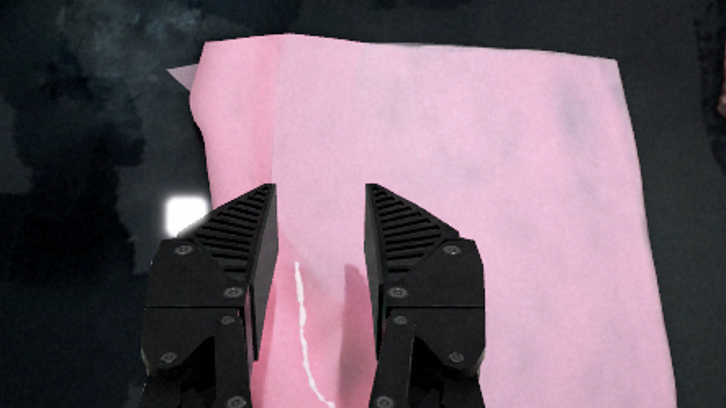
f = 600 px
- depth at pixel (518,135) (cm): 34.5
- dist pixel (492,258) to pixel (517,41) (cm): 13.5
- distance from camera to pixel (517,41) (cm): 36.2
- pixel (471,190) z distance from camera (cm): 32.8
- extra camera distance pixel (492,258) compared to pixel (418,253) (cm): 15.2
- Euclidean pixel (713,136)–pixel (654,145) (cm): 4.3
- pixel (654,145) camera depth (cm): 36.7
